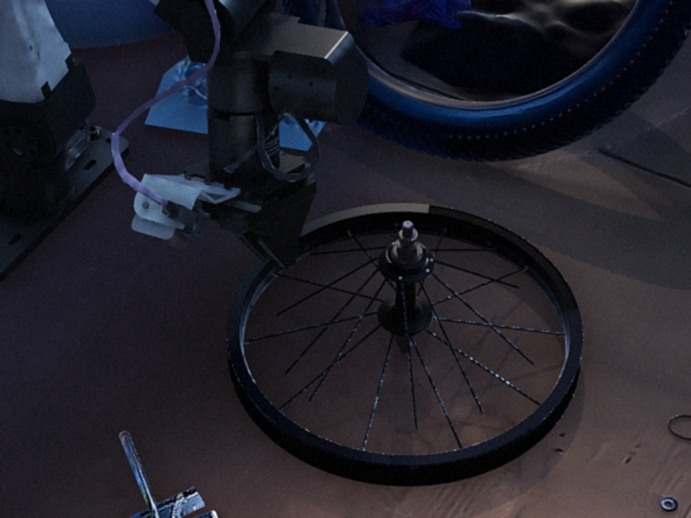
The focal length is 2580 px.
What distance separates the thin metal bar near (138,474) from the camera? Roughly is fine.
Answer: 2.0 meters
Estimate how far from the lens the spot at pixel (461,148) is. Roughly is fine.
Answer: 2.3 meters
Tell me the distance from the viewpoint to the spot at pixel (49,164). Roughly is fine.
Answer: 2.2 meters
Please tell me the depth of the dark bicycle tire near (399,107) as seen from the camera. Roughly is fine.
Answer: 2.3 meters
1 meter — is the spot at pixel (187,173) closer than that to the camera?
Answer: no
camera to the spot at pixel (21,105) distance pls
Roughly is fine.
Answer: 2.1 meters
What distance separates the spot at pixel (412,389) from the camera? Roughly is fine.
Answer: 2.1 meters
